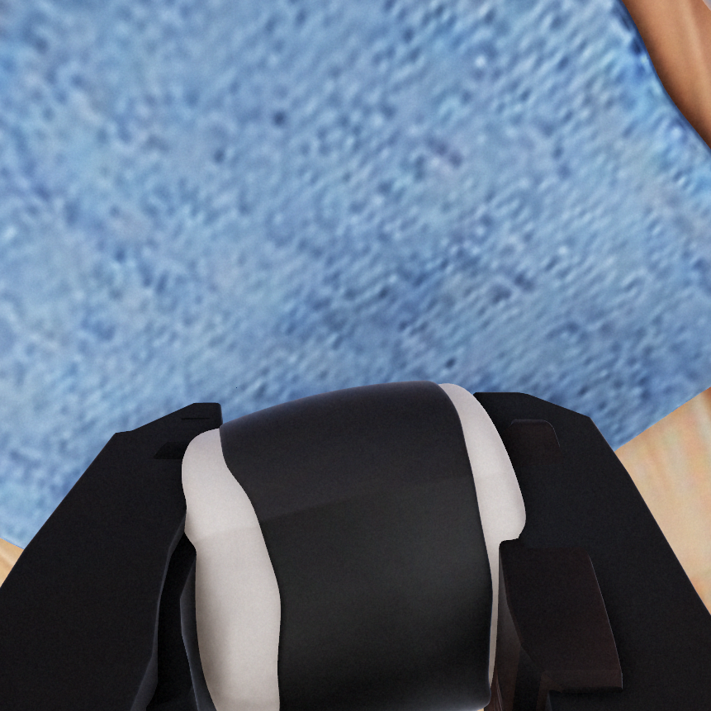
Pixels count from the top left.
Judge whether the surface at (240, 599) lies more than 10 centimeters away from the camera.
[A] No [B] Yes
[A]
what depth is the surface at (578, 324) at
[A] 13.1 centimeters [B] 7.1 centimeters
[A]
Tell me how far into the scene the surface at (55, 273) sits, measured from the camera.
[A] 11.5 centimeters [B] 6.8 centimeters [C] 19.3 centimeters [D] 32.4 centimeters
[A]
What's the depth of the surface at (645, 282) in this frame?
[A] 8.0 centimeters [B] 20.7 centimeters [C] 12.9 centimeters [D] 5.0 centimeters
[C]
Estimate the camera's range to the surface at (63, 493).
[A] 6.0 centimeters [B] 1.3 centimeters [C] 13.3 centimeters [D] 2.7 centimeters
[C]
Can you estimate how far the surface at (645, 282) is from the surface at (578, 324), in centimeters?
1.0 centimeters
